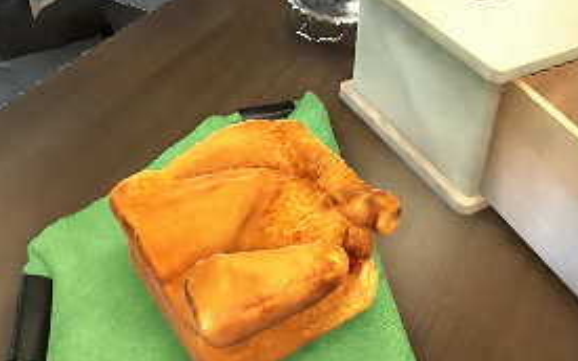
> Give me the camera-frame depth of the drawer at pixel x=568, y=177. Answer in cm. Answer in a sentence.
Seen from the camera, the drawer at pixel x=568, y=177 lies at a depth of 34 centimeters.
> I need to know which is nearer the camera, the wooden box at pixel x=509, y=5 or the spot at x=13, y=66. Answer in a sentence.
Of the wooden box at pixel x=509, y=5 and the spot at x=13, y=66, the camera is closer to the wooden box at pixel x=509, y=5.
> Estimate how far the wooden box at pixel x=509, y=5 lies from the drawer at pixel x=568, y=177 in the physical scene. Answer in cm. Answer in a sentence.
Measured in 3D, the distance from the drawer at pixel x=568, y=177 to the wooden box at pixel x=509, y=5 is 12 centimeters.
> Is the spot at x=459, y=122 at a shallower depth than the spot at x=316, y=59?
yes
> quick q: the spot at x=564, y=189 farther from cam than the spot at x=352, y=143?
no
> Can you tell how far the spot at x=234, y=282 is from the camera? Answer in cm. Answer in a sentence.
In this image, the depth of the spot at x=234, y=282 is roughly 29 centimeters.
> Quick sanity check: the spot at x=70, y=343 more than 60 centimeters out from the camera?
no
